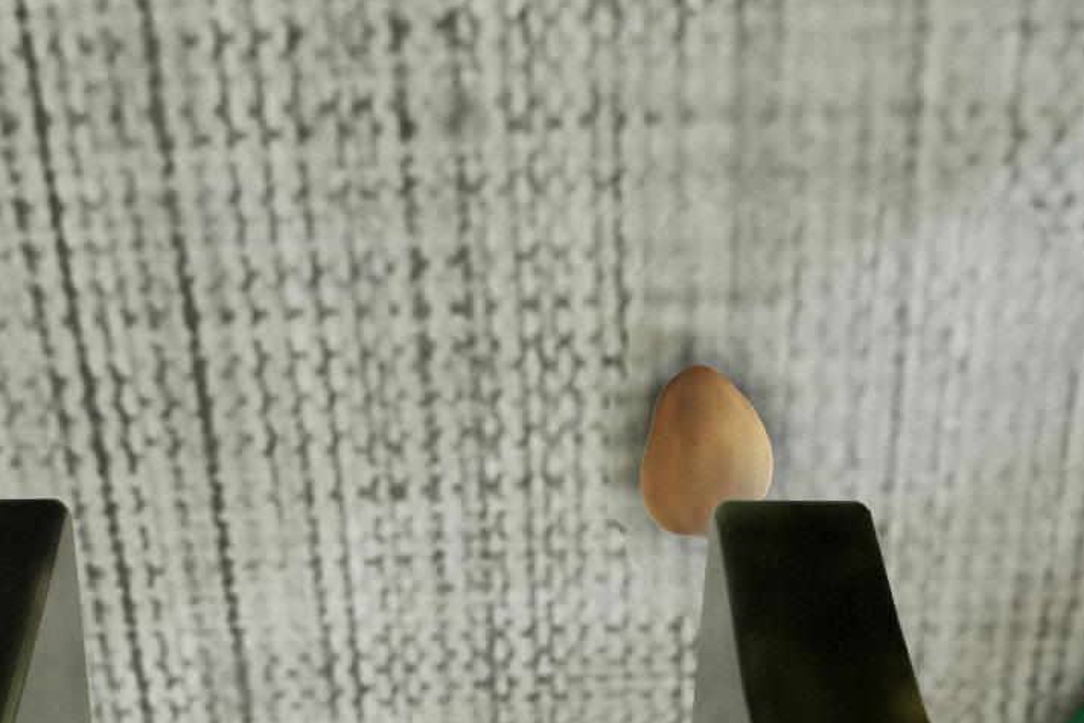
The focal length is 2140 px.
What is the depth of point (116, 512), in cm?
19.8
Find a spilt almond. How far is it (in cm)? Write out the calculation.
Pixel: (711, 429)
Endpoints: (647, 439), (773, 470)
Size in the image = √((773 - 647)² + (470 - 439)²) = 130 px
Real size ≈ 1.1 cm
Depth = focal length × real size / size in the image = 2140 × 1.1 / 130 = 18.1 cm
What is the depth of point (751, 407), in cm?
18.6
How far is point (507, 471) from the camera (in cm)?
19.5
